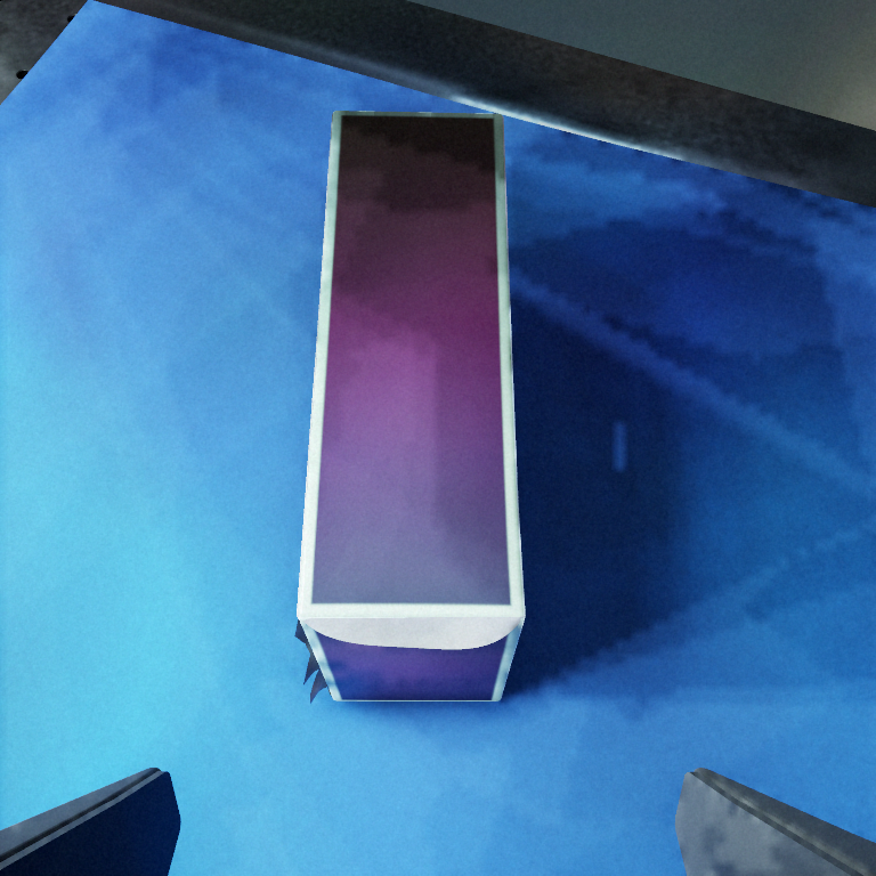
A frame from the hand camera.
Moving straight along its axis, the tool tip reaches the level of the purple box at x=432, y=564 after 3.9 centimeters.
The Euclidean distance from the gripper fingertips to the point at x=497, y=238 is 10.9 centimeters.
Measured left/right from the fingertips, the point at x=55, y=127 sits 11.8 centimeters to the left.
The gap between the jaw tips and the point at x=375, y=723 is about 7.9 centimeters.
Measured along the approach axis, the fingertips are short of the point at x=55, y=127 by 21.3 centimeters.
